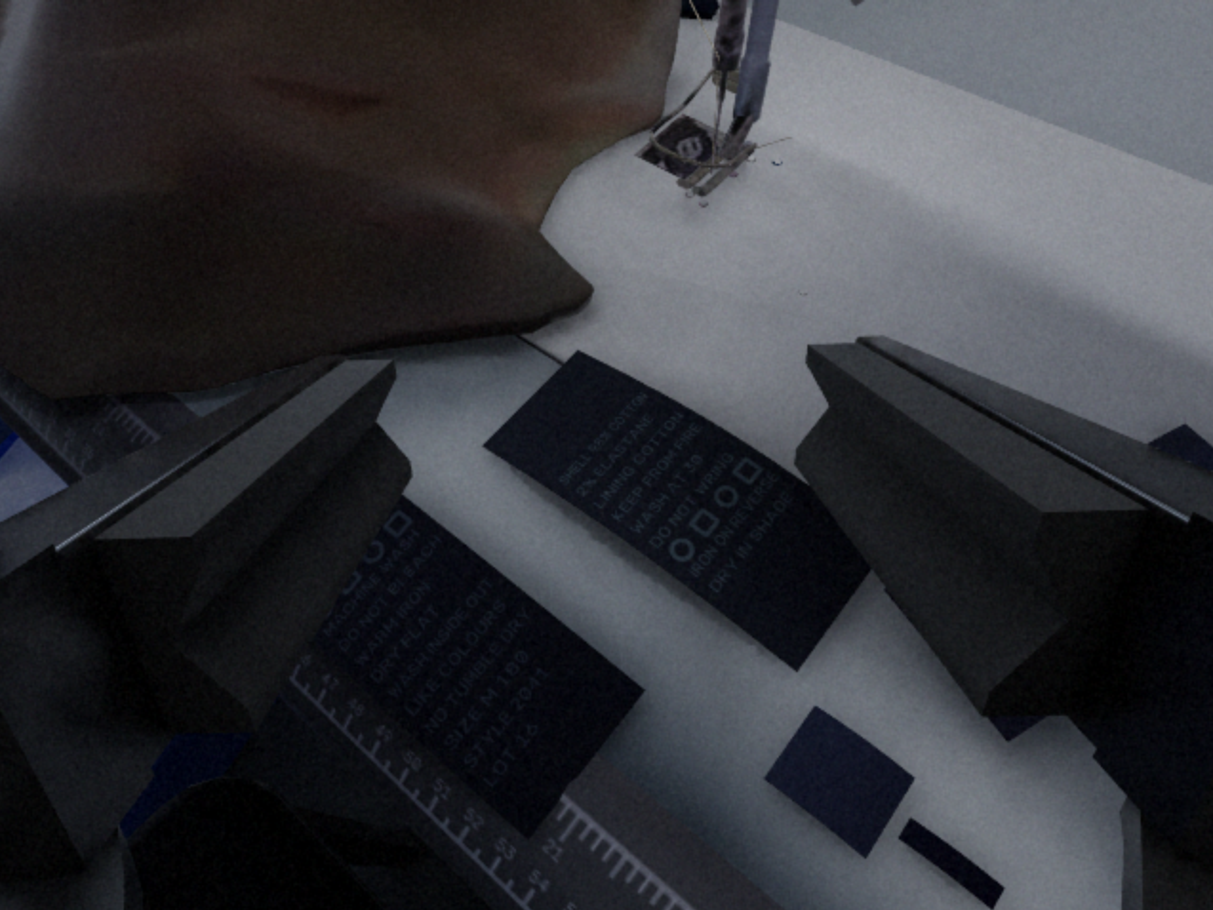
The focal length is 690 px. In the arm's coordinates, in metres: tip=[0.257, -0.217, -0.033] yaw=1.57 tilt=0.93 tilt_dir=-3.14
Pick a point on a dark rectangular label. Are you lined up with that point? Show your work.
Dark rectangular label: pixel (423, 594)
Going straight down, the gripper lands at: (604, 554)
Gap right in the picture ≈ -0.043 m
Gap up in the picture ≈ -0.012 m
Picture right, in the arm's axes = (cos(yaw), sin(yaw)) = (cos(1.57), sin(1.57)) = (0.001, 1.000)
Picture up, in the arm's axes = (-sin(yaw), cos(yaw)) = (-1.000, 0.001)
Move = gap right · picture right + gap up · picture up = -0.043 · (0.001, 1.000) + (-0.012) · (-1.000, 0.001) = (0.012, -0.043) m
Target = tip + move = (0.257, -0.217) + (0.012, -0.043) = (0.269, -0.260) m
Length of the move = √(0.012² + (-0.043)²) = 0.045 m
Lined up (within 0.02 m)? 0.045 ≥ 0.02, so no
